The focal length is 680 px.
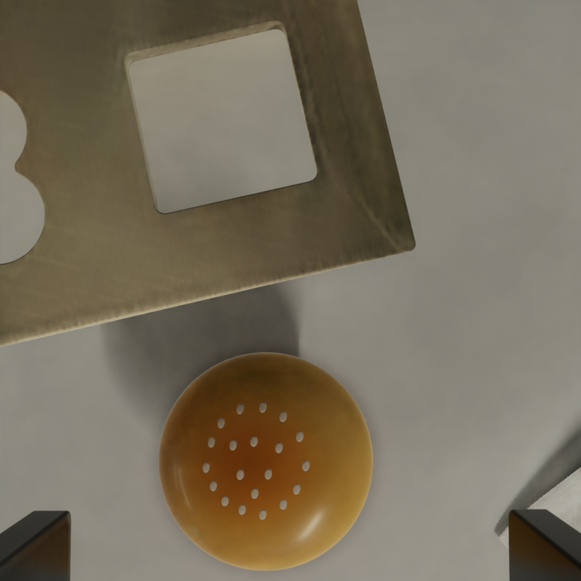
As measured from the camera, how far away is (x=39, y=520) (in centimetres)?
12.3

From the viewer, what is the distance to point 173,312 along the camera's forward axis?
270mm

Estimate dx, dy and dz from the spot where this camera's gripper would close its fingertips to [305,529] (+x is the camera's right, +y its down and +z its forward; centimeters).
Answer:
(0.5, 2.3, 7.3)

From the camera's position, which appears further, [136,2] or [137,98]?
[137,98]

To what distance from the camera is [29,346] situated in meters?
0.271

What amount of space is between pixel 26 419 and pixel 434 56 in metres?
0.218

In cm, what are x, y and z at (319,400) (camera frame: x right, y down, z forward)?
(0.9, 3.6, 22.2)

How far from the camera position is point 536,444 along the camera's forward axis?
0.871 feet

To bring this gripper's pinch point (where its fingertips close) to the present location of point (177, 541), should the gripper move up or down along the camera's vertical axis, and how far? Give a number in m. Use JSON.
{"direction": "down", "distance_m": 0.044}

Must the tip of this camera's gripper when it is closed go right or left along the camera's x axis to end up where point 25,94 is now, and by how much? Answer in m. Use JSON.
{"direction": "left", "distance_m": 0.056}

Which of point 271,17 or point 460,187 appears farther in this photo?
point 460,187

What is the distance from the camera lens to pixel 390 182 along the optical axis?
0.141m

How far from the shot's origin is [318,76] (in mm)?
142

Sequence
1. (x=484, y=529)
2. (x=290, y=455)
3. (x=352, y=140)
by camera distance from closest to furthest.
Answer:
(x=352, y=140) → (x=290, y=455) → (x=484, y=529)

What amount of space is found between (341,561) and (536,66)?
212 millimetres

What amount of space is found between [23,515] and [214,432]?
103 mm

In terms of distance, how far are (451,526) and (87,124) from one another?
205mm

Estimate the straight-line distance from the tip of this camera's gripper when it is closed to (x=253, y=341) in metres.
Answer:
0.130

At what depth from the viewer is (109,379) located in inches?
10.61

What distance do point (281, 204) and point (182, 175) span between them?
0.465ft

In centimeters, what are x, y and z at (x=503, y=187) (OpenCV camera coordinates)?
(8.5, -4.1, 27.1)

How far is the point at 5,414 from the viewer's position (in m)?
0.269

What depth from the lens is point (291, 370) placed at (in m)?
0.226

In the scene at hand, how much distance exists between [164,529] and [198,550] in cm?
1.6

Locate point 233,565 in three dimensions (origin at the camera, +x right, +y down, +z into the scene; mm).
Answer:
(-19, 92, 227)

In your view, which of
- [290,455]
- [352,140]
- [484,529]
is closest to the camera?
[352,140]
